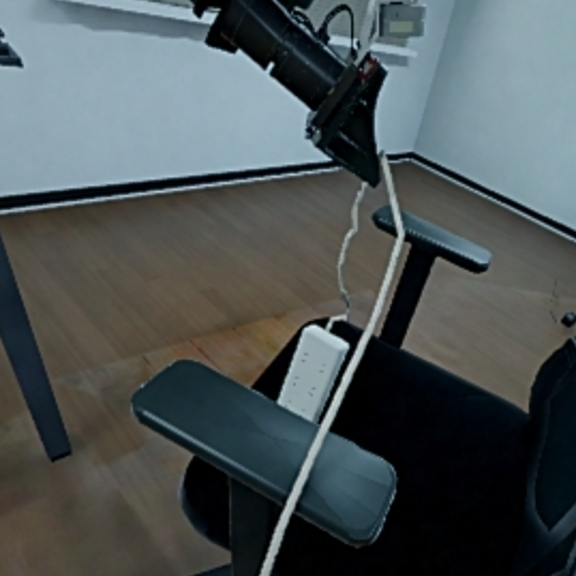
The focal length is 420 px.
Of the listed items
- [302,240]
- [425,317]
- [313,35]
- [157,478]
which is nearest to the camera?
[313,35]

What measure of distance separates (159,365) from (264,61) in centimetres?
128.3

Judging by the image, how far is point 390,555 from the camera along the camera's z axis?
1.767 feet

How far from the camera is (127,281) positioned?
6.290 feet

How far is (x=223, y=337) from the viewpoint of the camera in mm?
1685

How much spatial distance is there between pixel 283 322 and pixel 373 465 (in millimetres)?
1436

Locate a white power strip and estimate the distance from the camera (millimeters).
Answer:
(322, 371), 637 millimeters

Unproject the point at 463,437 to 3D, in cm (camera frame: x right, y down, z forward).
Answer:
(33.2, 28.1, 71.0)

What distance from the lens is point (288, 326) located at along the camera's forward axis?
1773 mm

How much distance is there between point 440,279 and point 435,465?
172.8 cm

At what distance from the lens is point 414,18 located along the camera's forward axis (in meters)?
0.37

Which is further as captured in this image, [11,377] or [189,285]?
[189,285]

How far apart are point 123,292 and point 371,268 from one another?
1173 millimetres

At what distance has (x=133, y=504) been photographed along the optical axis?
1131mm

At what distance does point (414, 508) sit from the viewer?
0.60 meters

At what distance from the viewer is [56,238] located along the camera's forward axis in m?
2.12

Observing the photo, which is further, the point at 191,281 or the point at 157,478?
the point at 191,281

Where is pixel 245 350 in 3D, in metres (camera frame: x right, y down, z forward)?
(-0.133, 0.246, 1.635)
